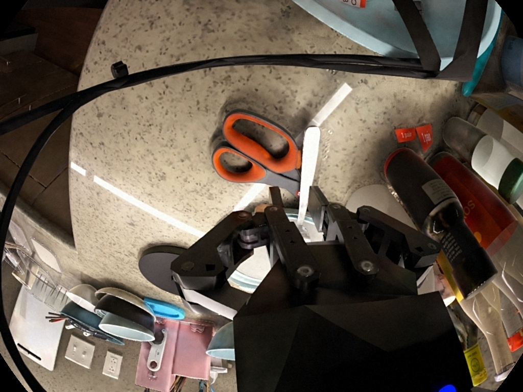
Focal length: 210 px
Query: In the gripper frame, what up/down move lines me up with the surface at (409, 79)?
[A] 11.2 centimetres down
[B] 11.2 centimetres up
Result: [B]
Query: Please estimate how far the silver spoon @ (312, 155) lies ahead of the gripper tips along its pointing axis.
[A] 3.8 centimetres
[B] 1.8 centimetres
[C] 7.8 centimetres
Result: [B]
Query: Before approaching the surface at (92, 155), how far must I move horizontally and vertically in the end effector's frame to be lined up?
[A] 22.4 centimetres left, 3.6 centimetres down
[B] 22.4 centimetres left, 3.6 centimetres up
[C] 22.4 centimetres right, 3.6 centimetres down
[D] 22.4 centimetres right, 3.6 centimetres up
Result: [B]
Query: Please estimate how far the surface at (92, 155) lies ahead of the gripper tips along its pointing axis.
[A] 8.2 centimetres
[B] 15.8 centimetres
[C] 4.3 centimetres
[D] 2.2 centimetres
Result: [C]
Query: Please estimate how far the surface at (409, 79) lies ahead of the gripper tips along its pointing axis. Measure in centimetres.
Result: 1.7 centimetres
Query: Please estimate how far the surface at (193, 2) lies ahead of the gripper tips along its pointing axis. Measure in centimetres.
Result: 0.9 centimetres
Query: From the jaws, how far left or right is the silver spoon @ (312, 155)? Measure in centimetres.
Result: 1.9 centimetres right
